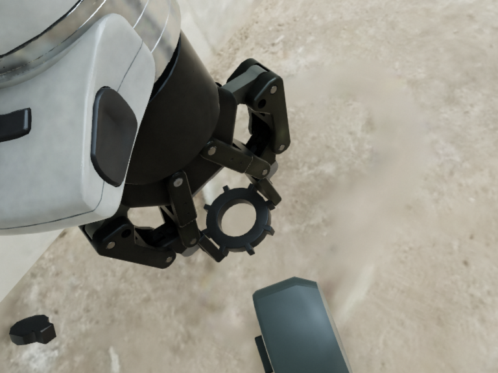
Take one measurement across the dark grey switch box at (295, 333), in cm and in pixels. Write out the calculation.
Actual size ≈ 6.1 cm
Edge pixels: (256, 346), (333, 321)
Apparent size = √((333 - 256)² + (346 - 321)²) = 81 px
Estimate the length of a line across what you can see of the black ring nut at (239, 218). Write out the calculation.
Actual size ≈ 4.5 cm
Edge pixels: (216, 242), (261, 196)
Apparent size = √((261 - 216)² + (242 - 196)²) = 64 px
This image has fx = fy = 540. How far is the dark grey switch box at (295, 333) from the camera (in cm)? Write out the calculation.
Distance from the camera = focal length · actual size / apparent size = 540 · 6.1 / 81 = 40.7 cm
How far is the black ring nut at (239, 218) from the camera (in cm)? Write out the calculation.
Distance from the camera = focal length · actual size / apparent size = 540 · 4.5 / 64 = 38.0 cm
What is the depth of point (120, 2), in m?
0.18
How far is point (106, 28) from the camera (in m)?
0.18
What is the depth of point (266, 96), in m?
0.30
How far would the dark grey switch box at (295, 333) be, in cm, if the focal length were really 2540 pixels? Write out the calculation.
Distance from the camera = focal length · actual size / apparent size = 2540 · 6.1 / 81 = 191.3 cm
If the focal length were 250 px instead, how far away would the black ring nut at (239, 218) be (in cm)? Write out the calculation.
Distance from the camera = focal length · actual size / apparent size = 250 · 4.5 / 64 = 17.6 cm
